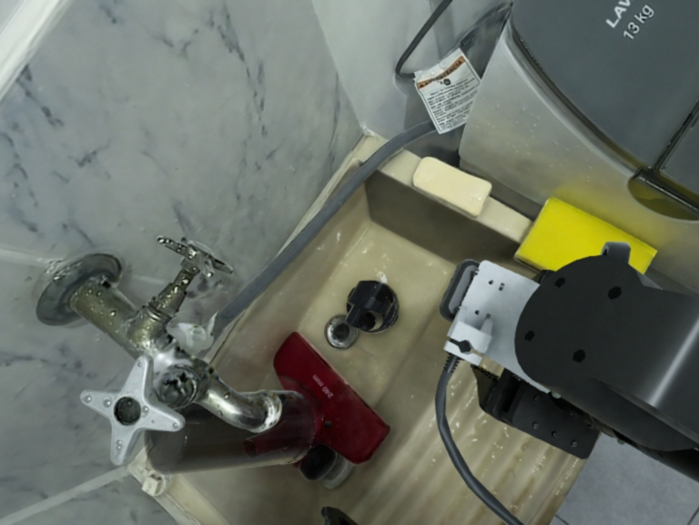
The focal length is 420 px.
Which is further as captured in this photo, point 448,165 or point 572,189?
point 448,165

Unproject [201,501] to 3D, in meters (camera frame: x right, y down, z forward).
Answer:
(-0.176, 0.285, 0.506)

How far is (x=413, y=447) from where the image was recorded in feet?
1.750

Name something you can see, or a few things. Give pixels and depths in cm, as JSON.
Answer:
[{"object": "metal valve handle", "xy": [197, 253], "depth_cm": 26.0}, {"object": "tap handle", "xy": [137, 414], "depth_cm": 20.4}, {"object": "metal wall tap", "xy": [78, 280], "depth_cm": 26.4}, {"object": "black power cord", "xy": [408, 51], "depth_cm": 48.1}, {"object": "cream soap bar", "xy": [459, 185], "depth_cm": 47.9}, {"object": "grey hose", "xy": [287, 257], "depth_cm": 44.3}]

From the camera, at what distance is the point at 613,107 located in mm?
338

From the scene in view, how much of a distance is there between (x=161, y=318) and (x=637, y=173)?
38.6cm

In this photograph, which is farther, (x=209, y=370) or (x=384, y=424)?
(x=384, y=424)

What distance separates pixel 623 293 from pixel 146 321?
0.248m

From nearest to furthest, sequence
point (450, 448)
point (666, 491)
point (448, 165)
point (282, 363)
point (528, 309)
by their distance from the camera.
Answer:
point (528, 309)
point (450, 448)
point (448, 165)
point (282, 363)
point (666, 491)

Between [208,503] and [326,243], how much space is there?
357 mm

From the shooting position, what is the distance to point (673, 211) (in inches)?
14.27

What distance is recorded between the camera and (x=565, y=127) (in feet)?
1.191

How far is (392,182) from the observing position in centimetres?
53.2

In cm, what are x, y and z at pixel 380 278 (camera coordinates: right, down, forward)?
(5.3, 2.6, 70.1)

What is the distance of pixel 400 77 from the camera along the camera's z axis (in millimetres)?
531

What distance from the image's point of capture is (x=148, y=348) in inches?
10.20

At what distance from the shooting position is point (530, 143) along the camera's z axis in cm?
41.8

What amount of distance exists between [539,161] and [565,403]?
0.892 feet
